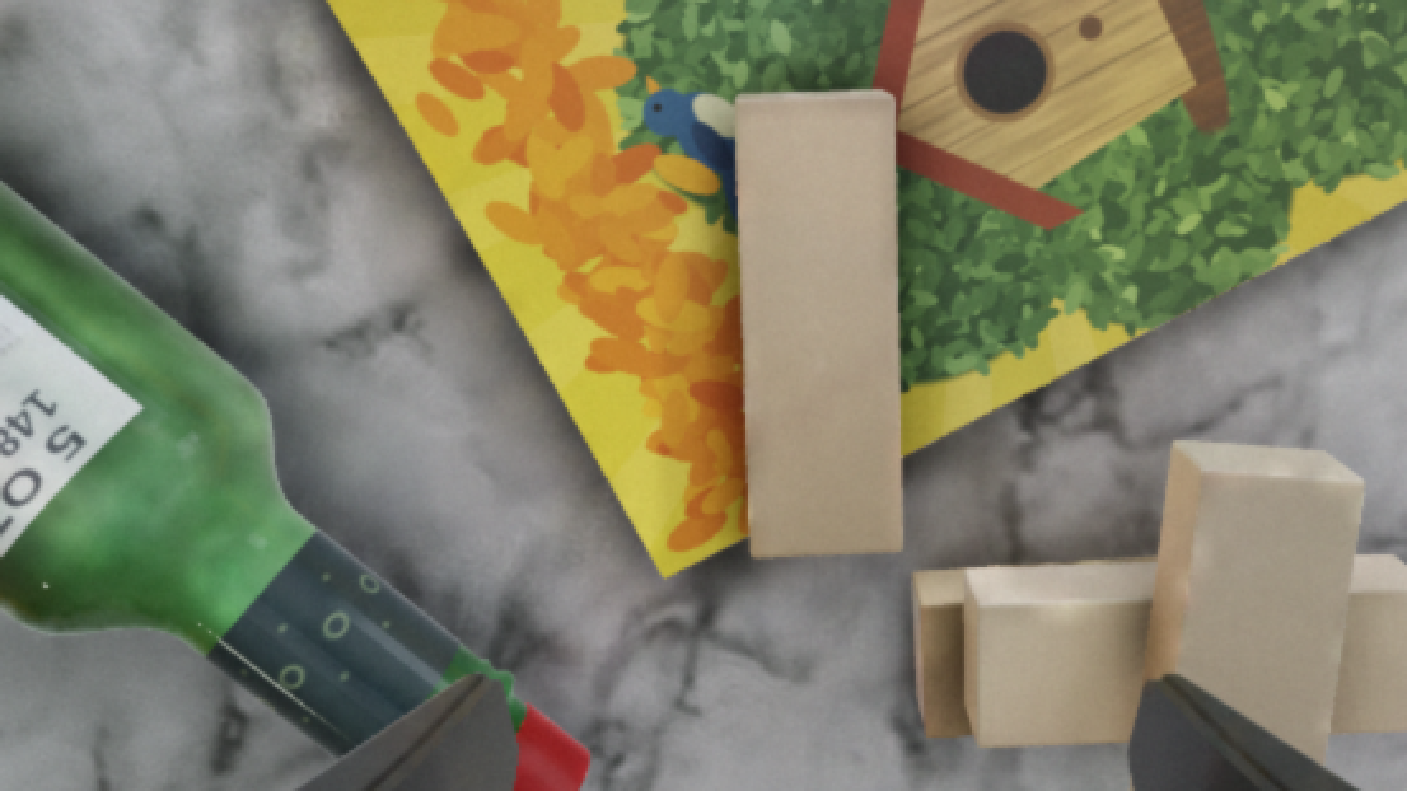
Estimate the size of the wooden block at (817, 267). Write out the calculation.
True span ≈ 7.5 cm
Opposite edges: (814, 91), (823, 554)
Span in the image = √((823 − 814)² + (554 − 91)²) = 463 px
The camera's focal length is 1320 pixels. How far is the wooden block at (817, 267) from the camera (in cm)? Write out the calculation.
Distance = focal length × true span ÷ span in the image = 1320 × 7.5 ÷ 463 = 21.4 cm
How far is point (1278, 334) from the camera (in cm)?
24.0
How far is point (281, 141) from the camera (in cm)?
22.9
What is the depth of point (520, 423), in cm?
23.7
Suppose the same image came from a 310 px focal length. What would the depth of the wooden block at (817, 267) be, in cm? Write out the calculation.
Distance = focal length × true span ÷ span in the image = 310 × 7.5 ÷ 463 = 5.0 cm
